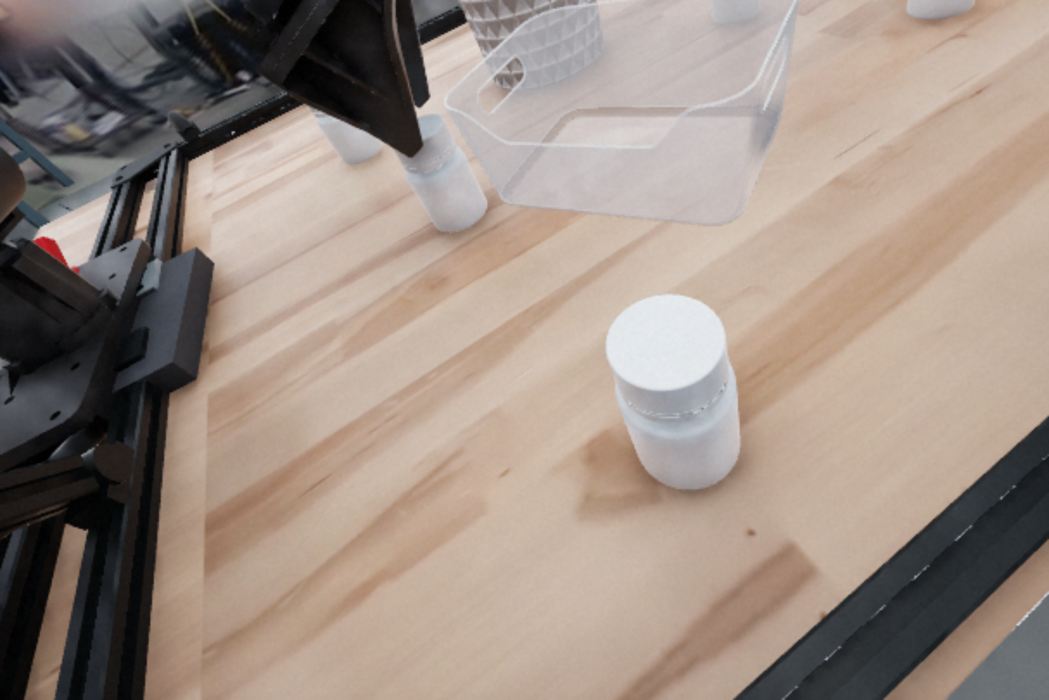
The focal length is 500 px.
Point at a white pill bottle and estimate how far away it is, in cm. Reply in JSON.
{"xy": [441, 190], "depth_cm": 33.4}
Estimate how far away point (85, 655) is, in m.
0.20
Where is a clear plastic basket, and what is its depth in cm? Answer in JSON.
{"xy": [676, 111], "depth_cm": 38.2}
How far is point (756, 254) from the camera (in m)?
0.27
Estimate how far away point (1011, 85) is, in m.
0.30
